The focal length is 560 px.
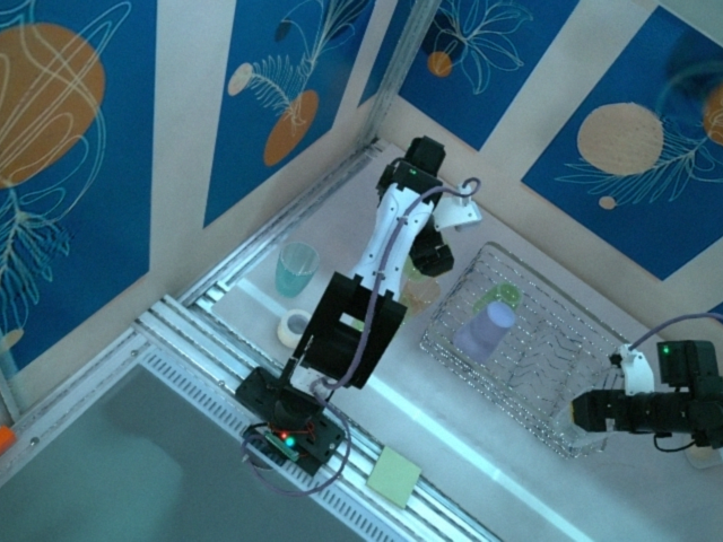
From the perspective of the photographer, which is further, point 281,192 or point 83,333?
point 281,192

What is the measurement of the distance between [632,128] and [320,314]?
89.6 centimetres

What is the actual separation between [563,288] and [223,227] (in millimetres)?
847

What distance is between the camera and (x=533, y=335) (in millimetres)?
1240

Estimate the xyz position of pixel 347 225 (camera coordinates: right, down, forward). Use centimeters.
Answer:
(-3.2, -10.5, 129.2)

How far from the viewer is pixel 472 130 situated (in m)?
1.37

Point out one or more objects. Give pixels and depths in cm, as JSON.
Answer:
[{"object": "metal wire dish rack", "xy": [496, 379], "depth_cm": 104.1}, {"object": "purple cup", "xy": [496, 320], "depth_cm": 105.9}, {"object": "teal cup", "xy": [285, 283], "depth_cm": 107.9}]

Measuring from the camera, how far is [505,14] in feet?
3.82

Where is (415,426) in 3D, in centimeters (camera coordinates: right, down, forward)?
(10.2, 29.3, 106.0)

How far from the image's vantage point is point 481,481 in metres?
1.04

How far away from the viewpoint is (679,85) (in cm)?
107.2

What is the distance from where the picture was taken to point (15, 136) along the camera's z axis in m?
0.52

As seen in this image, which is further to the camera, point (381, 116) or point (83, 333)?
point (381, 116)

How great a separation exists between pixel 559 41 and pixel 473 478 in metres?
0.88

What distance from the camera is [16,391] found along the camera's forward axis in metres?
0.81

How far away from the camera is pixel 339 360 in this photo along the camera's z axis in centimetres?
63.4

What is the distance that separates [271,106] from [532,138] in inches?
26.02

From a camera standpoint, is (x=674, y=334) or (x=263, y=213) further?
(x=674, y=334)
